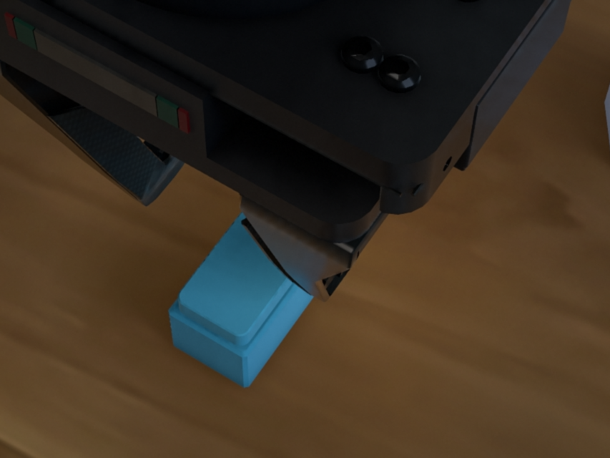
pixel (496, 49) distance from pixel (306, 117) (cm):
2.9
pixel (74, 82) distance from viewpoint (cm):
23.8
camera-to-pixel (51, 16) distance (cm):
22.7
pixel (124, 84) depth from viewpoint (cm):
22.8
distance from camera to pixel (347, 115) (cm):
21.1
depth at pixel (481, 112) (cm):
22.0
